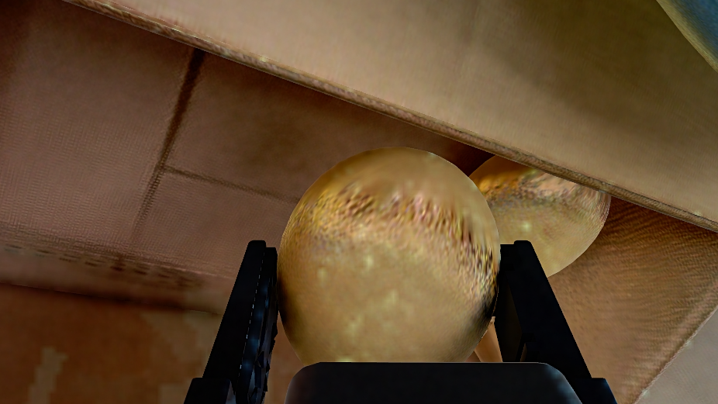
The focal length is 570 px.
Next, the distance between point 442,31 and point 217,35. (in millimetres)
41 mm
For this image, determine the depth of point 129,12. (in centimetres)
8.2 cm
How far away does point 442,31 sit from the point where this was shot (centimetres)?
10.4 cm
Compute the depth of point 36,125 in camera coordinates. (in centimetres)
15.1 cm
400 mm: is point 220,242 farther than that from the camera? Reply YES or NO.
NO
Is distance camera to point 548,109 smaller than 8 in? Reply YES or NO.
YES
